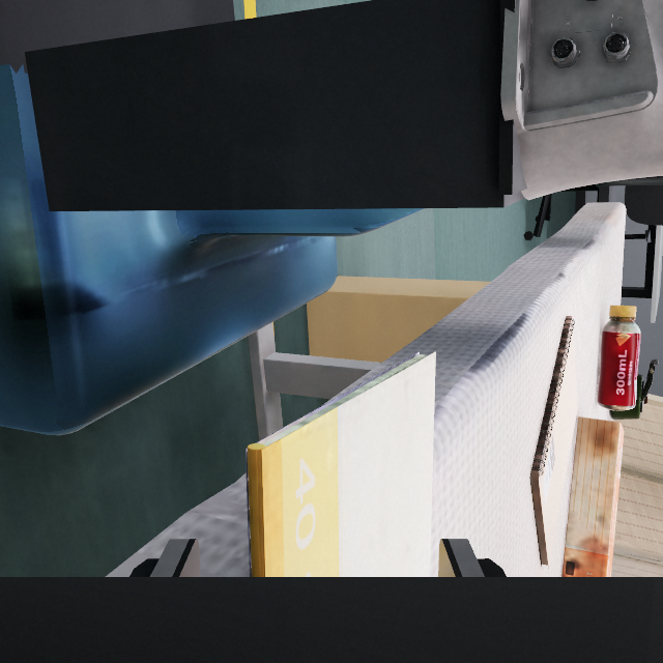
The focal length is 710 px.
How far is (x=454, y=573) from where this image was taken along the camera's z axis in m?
0.16

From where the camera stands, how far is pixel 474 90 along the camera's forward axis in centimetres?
46.4

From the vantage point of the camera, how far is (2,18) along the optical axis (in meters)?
0.81

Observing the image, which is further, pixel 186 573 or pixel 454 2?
pixel 454 2

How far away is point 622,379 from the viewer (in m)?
1.09

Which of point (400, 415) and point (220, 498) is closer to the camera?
point (400, 415)

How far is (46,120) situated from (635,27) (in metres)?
0.49

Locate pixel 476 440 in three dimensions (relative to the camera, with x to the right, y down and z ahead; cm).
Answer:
(9.0, 6.8, 44.2)

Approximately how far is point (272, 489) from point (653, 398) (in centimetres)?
175.6

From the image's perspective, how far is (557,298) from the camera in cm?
70.9

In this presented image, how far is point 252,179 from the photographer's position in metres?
0.56

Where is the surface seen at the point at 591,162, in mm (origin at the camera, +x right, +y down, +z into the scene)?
(172, -112, 469)

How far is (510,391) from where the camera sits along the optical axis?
525 mm

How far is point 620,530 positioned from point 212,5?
1.58 meters

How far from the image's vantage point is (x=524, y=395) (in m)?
0.58

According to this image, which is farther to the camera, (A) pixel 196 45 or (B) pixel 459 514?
(A) pixel 196 45

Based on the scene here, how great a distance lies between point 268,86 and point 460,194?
16.8 cm
